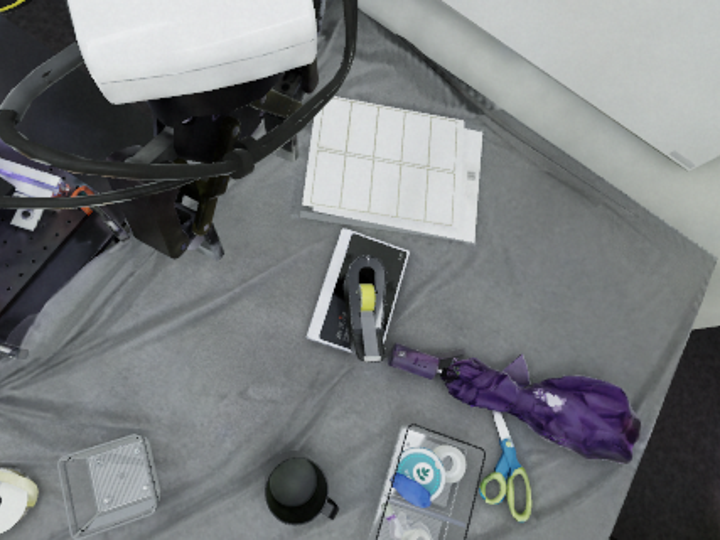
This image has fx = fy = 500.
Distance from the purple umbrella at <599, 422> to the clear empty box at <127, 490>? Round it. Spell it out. seventy centimetres
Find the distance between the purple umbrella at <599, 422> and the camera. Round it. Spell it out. seventy-eight centimetres
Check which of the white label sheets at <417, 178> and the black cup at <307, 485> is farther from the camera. the white label sheets
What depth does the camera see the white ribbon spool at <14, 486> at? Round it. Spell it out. sixty-five centimetres
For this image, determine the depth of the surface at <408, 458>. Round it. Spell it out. seventy-five centimetres
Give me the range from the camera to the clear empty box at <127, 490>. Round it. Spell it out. sixty-seven centimetres
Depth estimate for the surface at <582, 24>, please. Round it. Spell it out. seventy-five centimetres
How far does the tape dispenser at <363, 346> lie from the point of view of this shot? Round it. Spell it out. seventy-four centimetres
